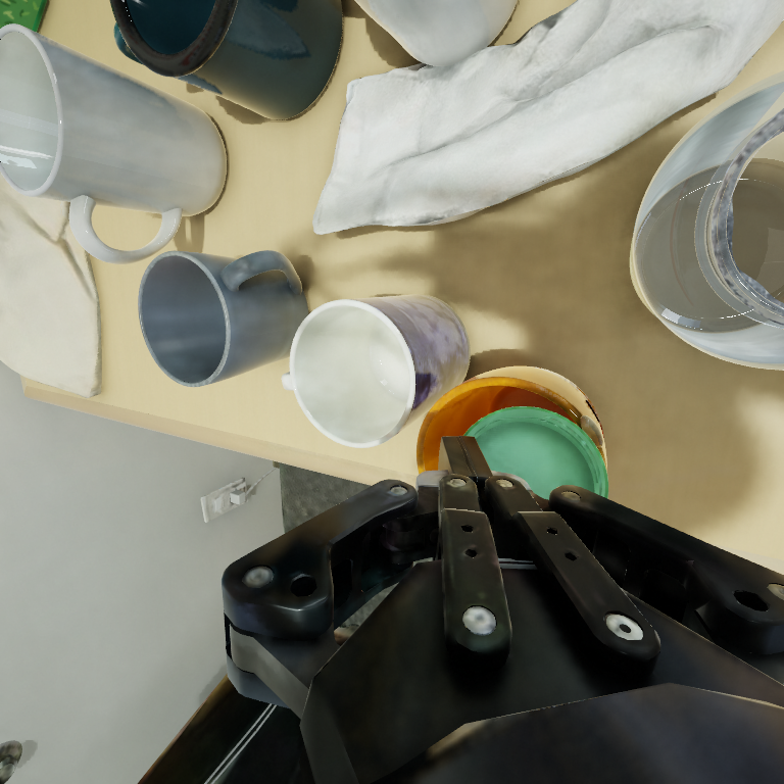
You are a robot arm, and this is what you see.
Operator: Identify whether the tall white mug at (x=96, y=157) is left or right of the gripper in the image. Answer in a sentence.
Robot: To reach the tall white mug at (x=96, y=157), the hand has to go left.
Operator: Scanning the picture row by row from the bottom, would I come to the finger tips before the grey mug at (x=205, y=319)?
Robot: Yes.
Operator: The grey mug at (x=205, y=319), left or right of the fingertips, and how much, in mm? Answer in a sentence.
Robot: Relative to the jaws, the side-to-side position of the grey mug at (x=205, y=319) is 174 mm left.
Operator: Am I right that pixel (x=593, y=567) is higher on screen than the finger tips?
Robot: No.
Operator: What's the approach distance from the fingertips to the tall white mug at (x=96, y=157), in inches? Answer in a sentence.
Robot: Ignoring sideways offset, the tall white mug at (x=96, y=157) is ahead of the fingertips along the approach axis by 5.2 in.
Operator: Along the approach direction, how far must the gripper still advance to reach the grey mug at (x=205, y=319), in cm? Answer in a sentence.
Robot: Measured along the approach axis, the fingertips are short of the grey mug at (x=205, y=319) by 18.4 cm.
